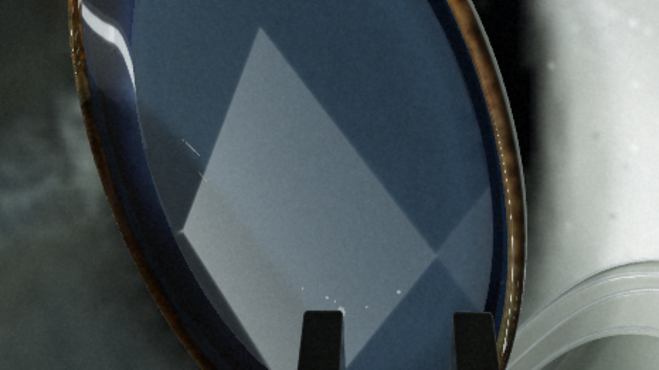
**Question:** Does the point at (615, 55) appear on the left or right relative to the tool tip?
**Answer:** right

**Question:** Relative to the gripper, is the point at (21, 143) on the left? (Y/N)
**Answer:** Y

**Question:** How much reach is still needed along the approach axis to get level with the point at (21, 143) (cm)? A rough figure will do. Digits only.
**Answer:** 20

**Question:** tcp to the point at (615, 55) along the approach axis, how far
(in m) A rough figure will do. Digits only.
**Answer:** 0.06

